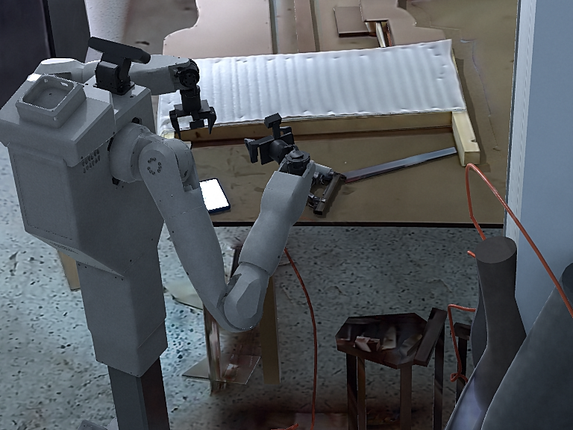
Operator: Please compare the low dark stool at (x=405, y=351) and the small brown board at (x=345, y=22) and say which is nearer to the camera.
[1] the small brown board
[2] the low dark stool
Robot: [2]
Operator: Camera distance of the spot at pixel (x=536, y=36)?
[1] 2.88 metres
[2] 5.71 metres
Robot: [1]
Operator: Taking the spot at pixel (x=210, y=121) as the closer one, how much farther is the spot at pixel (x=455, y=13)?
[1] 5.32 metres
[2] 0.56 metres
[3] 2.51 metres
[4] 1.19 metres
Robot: [4]
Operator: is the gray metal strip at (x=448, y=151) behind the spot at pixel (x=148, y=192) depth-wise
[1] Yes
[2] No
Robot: [1]
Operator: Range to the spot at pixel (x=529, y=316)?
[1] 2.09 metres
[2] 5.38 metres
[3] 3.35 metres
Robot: [3]
